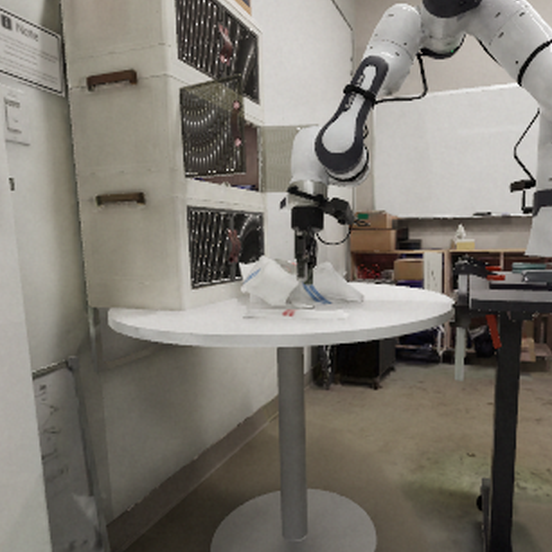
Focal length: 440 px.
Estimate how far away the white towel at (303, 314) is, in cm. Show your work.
Real size ≈ 23.2 cm
Edges: (243, 314), (350, 314)
Apparent size = 350 − 243 = 107 px
Depth = focal length × real size / apparent size = 440 × 23.2 / 107 = 95.4 cm
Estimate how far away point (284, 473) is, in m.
1.289
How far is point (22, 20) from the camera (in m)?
0.980
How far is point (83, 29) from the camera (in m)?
1.029
